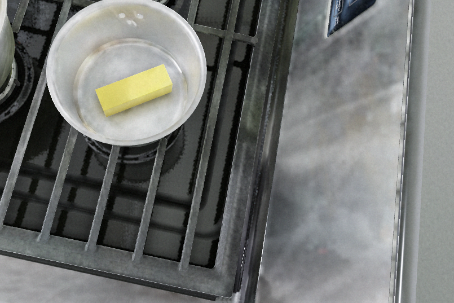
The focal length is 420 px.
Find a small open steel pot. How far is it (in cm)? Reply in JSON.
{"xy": [124, 43], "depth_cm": 49.3}
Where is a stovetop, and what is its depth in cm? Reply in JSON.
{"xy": [198, 277], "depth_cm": 44.2}
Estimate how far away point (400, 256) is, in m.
0.22
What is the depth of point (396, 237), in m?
0.22
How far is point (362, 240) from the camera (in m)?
0.25
